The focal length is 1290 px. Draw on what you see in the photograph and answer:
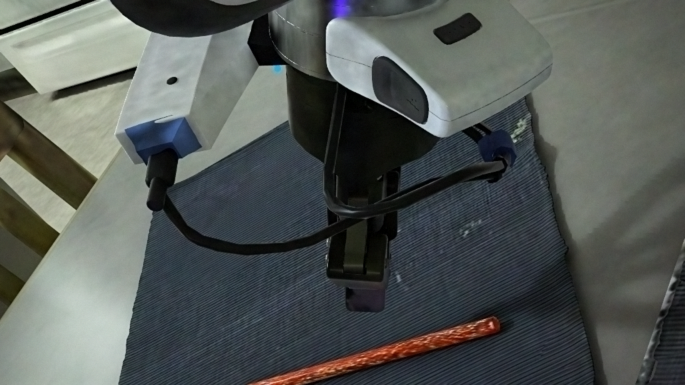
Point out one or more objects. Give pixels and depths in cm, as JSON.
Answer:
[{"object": "orange straw", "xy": [388, 350], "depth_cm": 72.7}]

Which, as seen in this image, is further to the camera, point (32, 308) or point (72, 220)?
point (72, 220)

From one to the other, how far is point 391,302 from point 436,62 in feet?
0.906

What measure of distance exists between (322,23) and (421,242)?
284mm

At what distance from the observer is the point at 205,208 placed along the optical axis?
100.5 centimetres

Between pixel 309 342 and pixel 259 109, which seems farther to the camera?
pixel 259 109

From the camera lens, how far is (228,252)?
0.527 metres

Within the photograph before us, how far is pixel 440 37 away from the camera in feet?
1.740

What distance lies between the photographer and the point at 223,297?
0.893 m

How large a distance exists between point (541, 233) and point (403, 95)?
0.230 m

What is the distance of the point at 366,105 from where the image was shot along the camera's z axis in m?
0.576

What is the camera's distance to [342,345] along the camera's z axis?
771 millimetres

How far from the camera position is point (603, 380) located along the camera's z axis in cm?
62.9

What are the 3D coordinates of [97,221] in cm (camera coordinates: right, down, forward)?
(-21.1, 2.5, 111.3)

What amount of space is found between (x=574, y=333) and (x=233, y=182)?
0.412 m

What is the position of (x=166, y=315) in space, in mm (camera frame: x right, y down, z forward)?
(-125, 87, 921)

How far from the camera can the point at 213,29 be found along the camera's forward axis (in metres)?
0.476

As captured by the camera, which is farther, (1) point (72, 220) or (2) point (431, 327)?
(1) point (72, 220)
